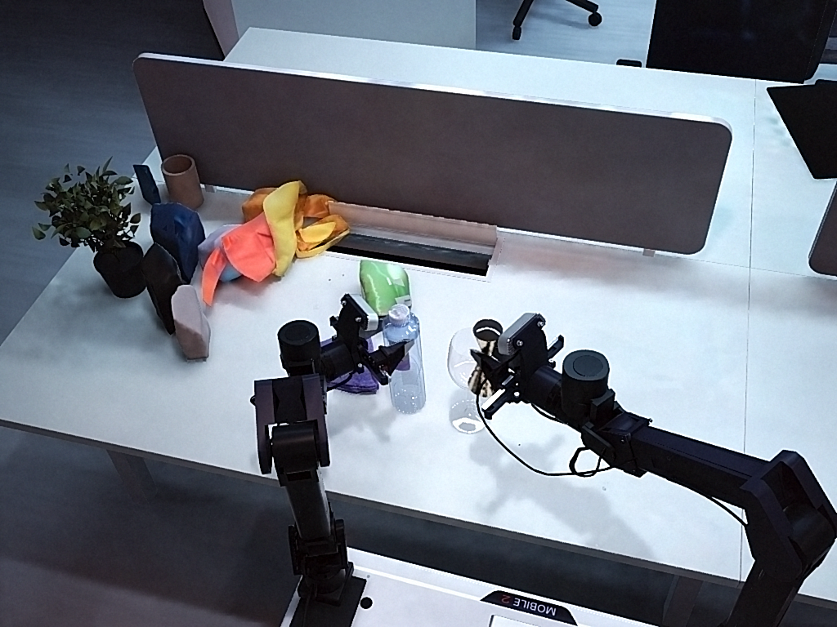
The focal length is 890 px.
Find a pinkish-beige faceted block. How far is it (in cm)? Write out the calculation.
Position in the image: (199, 332)
Edge pixels: (184, 285), (198, 359)
Size in pixels = √((198 − 184)² + (359 − 285)²) = 75 px
Actual size ≈ 14.3 cm
Distance from the camera = focal length × actual size / size in pixels = 890 × 14.3 / 75 = 169.7 cm
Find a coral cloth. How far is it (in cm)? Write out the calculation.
Position in the image: (251, 239)
Edge pixels: (202, 273), (272, 238)
Size in pixels = √((272 − 202)² + (273 − 238)²) = 78 px
Actual size ≈ 16.1 cm
Distance from the camera = focal length × actual size / size in pixels = 890 × 16.1 / 78 = 183.7 cm
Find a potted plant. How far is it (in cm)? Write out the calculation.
Position in the image: (119, 267)
Edge pixels: (78, 183), (121, 297)
Size in pixels = √((121 − 78)² + (297 − 183)²) = 122 px
Actual size ≈ 24.9 cm
Distance from the camera = focal length × actual size / size in pixels = 890 × 24.9 / 122 = 181.6 cm
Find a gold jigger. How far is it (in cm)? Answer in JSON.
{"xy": [493, 329], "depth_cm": 127.0}
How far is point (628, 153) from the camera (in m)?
1.67
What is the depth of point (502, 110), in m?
1.68
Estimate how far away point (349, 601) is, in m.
1.34
